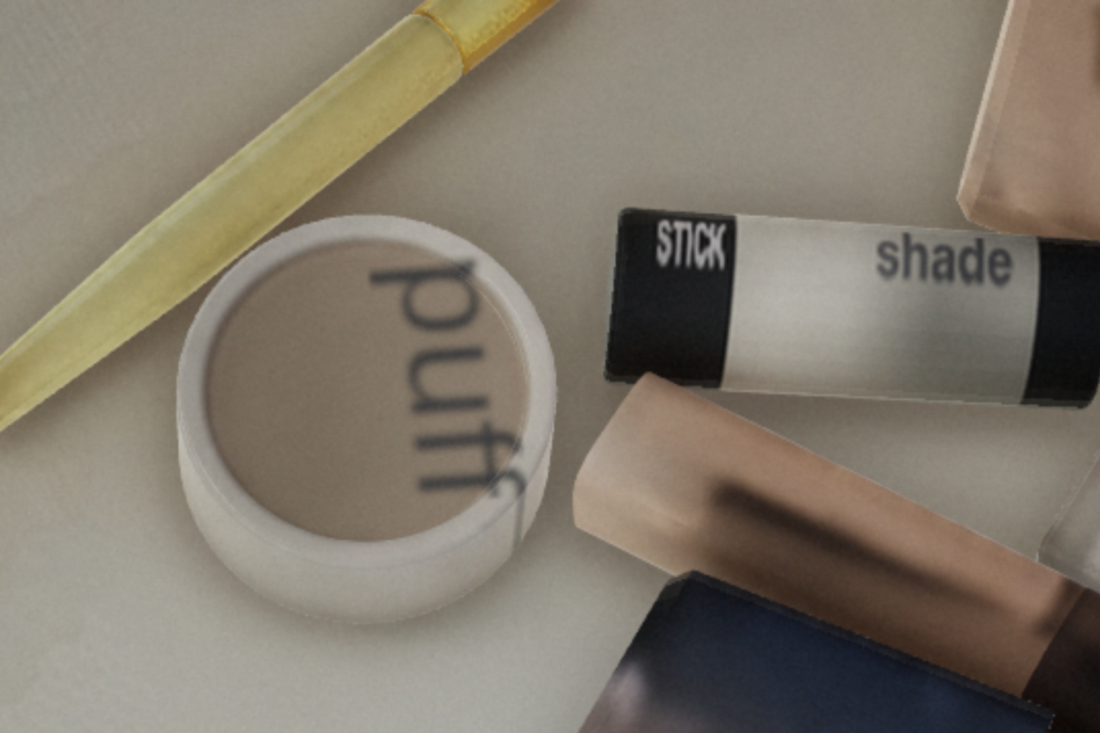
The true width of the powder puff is 4.6 centimeters.
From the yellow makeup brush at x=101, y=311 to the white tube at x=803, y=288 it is 8.9 centimeters.
